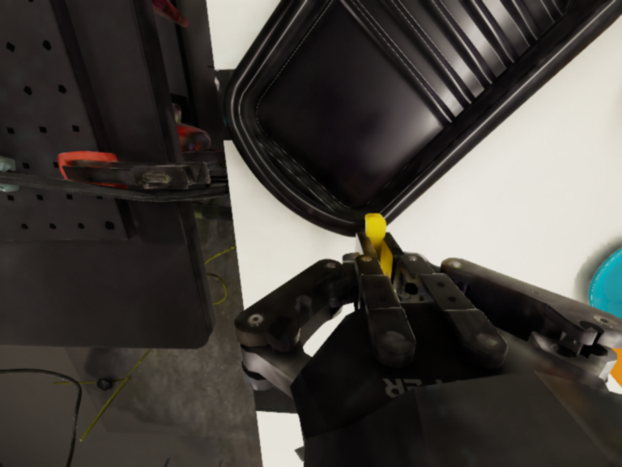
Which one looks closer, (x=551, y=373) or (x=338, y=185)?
(x=551, y=373)

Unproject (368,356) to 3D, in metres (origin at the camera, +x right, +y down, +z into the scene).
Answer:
(0.017, 0.036, 0.073)

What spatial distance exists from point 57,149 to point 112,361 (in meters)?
1.72

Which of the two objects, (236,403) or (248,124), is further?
(236,403)

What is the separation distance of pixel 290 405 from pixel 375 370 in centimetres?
32.3

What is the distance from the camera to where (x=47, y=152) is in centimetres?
19.2

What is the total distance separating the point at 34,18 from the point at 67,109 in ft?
0.17

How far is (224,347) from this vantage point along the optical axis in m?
1.33

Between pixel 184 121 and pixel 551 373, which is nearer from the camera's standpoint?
pixel 551 373

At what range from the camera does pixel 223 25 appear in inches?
7.08

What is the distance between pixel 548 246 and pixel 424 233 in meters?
0.11

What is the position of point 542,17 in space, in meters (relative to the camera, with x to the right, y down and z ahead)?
(0.154, -0.143, 0.167)

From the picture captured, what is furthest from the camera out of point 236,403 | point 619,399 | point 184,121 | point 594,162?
point 236,403

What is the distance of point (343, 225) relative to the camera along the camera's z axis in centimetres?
19.8

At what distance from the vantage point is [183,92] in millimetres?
850

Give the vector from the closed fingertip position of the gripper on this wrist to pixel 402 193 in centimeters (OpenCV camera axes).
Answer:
(2.7, -3.8, 1.5)

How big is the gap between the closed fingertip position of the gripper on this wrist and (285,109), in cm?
12.4

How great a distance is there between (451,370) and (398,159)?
0.17 meters

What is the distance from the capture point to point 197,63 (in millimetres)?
851

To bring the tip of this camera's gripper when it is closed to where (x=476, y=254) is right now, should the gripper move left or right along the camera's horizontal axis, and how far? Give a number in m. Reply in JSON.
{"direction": "right", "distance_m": 0.114}

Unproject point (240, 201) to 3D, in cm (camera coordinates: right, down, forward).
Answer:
(-6.4, -2.9, 22.8)

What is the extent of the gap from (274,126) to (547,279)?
0.29m

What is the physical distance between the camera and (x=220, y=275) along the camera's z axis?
3.821ft

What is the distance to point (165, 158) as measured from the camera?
202mm

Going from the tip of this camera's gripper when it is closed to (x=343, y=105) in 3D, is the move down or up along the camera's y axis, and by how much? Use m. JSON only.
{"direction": "up", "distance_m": 0.106}

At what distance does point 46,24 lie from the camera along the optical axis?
0.16 m

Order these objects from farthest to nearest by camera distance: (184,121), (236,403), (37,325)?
(236,403), (184,121), (37,325)
